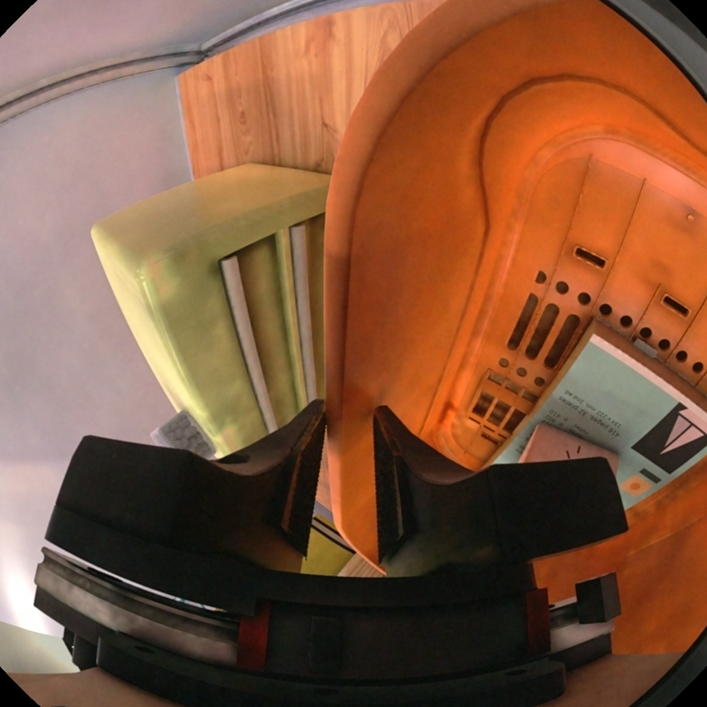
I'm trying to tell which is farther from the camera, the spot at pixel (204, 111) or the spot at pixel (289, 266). The spot at pixel (204, 111) is further away.
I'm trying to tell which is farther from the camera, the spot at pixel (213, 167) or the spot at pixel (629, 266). The spot at pixel (213, 167) is further away.
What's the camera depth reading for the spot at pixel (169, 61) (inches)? 10.2 in, roughly.
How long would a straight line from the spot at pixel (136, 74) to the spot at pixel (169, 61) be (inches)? It's about 1.9 in.
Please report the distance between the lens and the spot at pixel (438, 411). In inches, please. Somewhere near 11.6 in.
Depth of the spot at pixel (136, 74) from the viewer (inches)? Somewhere near 9.7 in.
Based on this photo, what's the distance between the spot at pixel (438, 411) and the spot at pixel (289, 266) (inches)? That's roughly 7.2 in.
